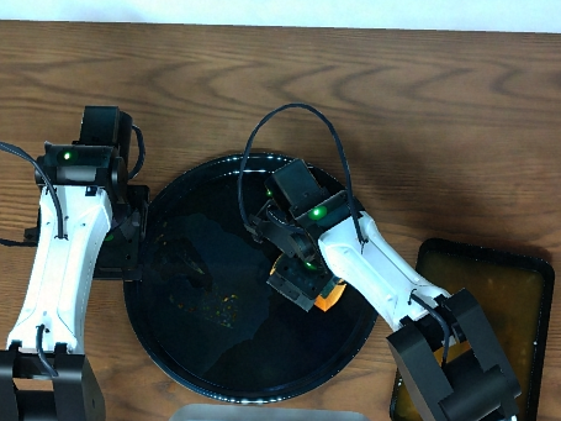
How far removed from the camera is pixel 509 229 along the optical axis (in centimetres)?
137.0

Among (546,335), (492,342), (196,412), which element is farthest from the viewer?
(546,335)

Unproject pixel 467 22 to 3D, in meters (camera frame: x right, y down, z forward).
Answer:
(0.283, -0.283, 1.464)

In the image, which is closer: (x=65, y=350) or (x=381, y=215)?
(x=65, y=350)

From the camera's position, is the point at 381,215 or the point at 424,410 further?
the point at 381,215

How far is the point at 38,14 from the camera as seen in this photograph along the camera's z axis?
1504mm

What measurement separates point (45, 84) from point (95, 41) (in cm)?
10.4

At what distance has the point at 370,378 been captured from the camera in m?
1.303

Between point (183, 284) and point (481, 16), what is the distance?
23.40 inches

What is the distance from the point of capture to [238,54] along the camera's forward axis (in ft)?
4.874

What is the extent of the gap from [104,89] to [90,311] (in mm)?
348

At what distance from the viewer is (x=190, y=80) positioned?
147.3 centimetres

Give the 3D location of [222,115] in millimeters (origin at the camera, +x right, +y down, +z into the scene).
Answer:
(-87, -142, 1451)

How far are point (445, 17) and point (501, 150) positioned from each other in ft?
0.715

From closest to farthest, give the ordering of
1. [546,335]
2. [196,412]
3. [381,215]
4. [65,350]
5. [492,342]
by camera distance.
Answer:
[196,412]
[65,350]
[492,342]
[546,335]
[381,215]

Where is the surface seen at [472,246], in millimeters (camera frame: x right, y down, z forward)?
(262, 49, 1317)

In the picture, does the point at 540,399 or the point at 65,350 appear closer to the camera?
the point at 65,350

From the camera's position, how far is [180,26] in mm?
1508

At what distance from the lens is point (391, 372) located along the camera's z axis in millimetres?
1305

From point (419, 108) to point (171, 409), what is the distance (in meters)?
0.567

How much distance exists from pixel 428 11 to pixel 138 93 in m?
0.452

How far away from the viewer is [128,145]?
1075 mm

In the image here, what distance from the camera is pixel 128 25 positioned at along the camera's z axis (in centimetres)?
151.2
